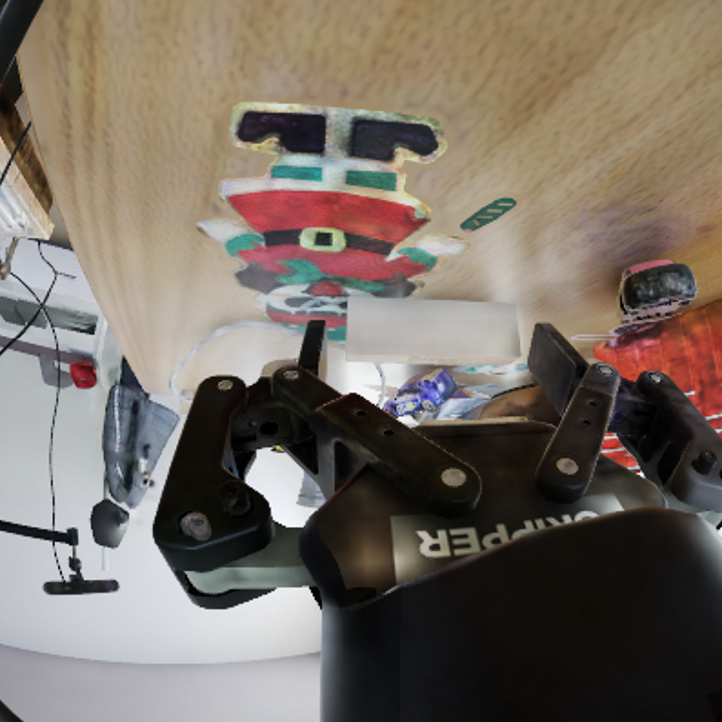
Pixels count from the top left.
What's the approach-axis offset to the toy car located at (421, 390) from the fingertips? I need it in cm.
Still 7.7 centimeters.
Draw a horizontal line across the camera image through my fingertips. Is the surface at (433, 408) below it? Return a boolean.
True.
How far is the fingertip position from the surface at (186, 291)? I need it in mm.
111 millimeters in a straight line.
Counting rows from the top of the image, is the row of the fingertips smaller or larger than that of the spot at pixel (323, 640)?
The row number is smaller for the fingertips.
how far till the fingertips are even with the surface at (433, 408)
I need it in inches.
Approximately 2.6 inches.
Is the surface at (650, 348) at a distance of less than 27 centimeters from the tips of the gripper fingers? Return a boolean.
True
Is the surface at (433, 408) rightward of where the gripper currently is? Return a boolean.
True
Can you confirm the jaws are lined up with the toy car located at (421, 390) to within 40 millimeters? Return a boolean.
False
